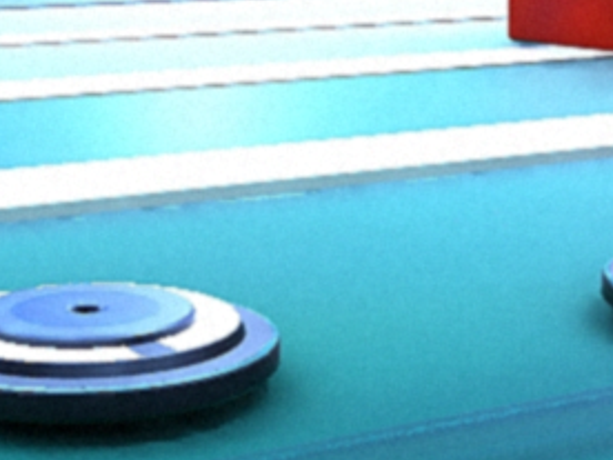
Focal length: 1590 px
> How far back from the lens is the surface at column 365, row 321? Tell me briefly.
Somewhere near 238 mm.
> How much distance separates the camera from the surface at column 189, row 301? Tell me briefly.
I'd say 215 mm.
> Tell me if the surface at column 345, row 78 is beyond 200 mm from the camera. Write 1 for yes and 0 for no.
1
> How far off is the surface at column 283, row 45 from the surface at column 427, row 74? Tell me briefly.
Straight line: 110 mm.
